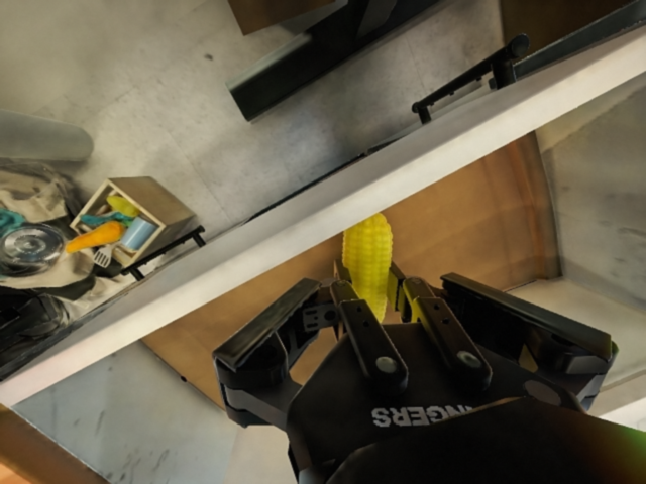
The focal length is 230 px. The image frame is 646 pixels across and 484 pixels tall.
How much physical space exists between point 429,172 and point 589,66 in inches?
2.55

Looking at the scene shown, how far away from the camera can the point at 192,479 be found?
165 mm

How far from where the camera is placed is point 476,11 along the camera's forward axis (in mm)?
537

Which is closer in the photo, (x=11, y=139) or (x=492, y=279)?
(x=492, y=279)

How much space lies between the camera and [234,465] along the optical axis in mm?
192

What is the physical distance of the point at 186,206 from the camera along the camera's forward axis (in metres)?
0.612

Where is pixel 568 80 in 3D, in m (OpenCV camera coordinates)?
(0.088, -0.058, 0.082)

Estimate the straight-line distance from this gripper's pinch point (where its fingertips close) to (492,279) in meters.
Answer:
0.126

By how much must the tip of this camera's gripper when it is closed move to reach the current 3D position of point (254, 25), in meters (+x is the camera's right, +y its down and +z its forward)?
(-0.175, -0.485, 0.323)

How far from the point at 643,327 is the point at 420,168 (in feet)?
0.607

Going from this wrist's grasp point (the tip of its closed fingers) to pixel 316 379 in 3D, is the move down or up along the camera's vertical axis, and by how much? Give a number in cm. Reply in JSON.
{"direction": "down", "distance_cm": 2.3}

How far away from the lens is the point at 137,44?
0.506m

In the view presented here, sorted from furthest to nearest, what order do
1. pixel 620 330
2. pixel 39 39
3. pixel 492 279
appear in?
pixel 39 39 → pixel 492 279 → pixel 620 330

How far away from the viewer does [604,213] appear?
0.463 ft

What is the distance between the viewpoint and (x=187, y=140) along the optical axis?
56.7 cm

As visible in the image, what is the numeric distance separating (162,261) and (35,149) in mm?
327

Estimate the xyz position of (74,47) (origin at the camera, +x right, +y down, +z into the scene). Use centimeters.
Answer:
(-54.0, -42.2, 49.9)

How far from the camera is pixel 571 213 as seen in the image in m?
0.160

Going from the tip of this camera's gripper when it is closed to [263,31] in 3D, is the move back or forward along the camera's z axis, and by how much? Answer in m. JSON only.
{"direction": "forward", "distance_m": 0.346}

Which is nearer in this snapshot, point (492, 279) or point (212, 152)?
point (492, 279)

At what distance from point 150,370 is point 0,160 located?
796 millimetres

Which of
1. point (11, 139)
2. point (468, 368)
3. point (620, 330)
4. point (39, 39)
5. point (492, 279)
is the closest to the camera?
point (468, 368)

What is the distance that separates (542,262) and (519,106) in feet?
0.552

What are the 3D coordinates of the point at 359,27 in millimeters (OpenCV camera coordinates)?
(73, -427, 458)

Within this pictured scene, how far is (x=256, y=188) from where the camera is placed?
613 millimetres

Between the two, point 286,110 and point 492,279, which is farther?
point 286,110

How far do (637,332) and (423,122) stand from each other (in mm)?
340
